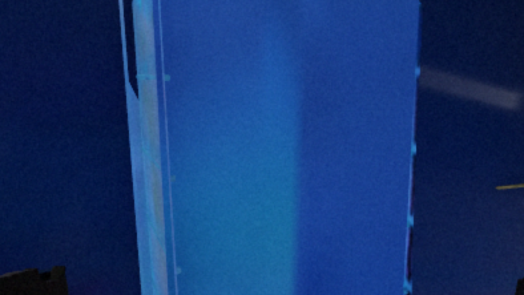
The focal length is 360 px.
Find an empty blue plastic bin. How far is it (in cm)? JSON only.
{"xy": [289, 192], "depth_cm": 11.3}
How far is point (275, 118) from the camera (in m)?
0.108
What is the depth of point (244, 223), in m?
0.109
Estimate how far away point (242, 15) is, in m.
0.100
